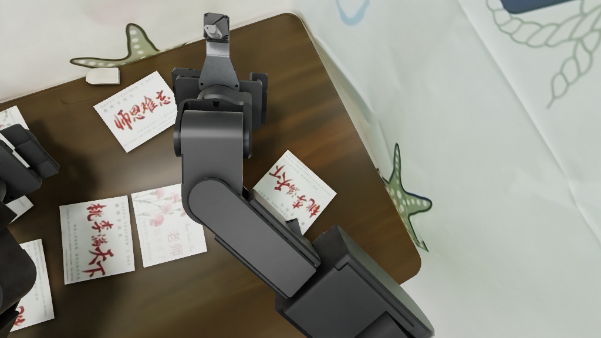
<question>What distance is the white greeting card at (x=87, y=237) from the camera at (cm)?</question>
<answer>That's 45.0 cm.</answer>
<question>Which is the more faraway one, the spot at (x=296, y=237) or the white eraser at (x=113, y=73)?</question>
<answer>The white eraser at (x=113, y=73) is deeper.</answer>
<question>More than 80 cm between the camera and the spot at (x=136, y=114)? (yes/no)</question>
<answer>no</answer>
<question>Estimate depth: the spot at (x=143, y=115). In cm, please.</question>
<answer>49.6 cm.</answer>
<question>Q: distance between the white greeting card at (x=87, y=237) and the spot at (x=136, y=114) (cm)?</question>
<answer>The distance is about 19.7 cm.</answer>
<question>Tell me: the spot at (x=275, y=253) or the spot at (x=172, y=230), which is nearer the camera?</question>
<answer>The spot at (x=275, y=253) is closer to the camera.</answer>
